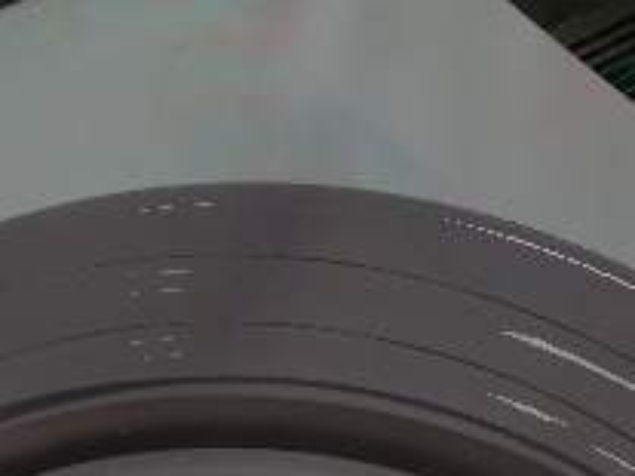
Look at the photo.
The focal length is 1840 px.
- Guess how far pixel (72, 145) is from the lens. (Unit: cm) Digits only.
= 40.5
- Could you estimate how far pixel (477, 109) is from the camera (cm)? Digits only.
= 44.1
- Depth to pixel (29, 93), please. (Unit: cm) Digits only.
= 41.5
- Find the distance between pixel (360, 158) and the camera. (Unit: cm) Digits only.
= 42.1
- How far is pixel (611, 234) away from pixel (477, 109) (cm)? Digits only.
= 4.6
